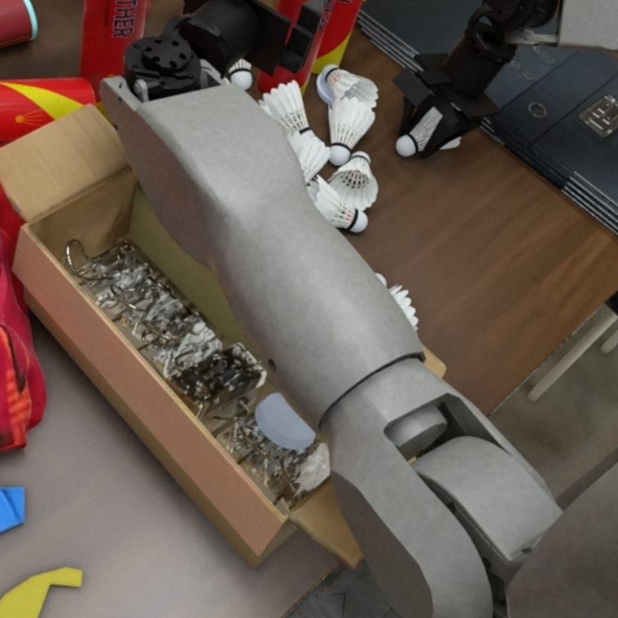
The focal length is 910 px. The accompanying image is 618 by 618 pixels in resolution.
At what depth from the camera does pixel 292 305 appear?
622mm

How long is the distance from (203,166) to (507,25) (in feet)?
1.44

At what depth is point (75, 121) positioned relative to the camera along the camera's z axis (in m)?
0.82

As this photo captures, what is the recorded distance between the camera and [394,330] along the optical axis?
2.035 feet

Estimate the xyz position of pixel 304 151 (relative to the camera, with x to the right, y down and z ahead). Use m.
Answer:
(-0.005, -0.172, 0.991)

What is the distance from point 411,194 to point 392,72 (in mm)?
201

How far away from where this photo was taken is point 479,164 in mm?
1113

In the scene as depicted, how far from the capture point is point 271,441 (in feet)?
2.72

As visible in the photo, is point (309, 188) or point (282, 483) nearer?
point (282, 483)

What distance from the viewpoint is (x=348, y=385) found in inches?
23.75

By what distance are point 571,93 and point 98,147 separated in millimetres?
676

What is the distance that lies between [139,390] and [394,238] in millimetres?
381

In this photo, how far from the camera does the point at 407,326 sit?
2.085ft

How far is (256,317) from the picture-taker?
2.100ft

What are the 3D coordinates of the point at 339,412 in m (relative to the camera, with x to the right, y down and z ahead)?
(0.020, 0.068, 0.610)

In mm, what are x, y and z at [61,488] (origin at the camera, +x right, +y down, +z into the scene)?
(-204, 147, 794)

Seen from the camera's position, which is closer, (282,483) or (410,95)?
(282,483)

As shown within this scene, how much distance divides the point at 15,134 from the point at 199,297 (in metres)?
0.24

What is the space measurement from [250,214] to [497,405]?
0.40 m

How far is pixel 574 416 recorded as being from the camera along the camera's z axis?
6.130ft
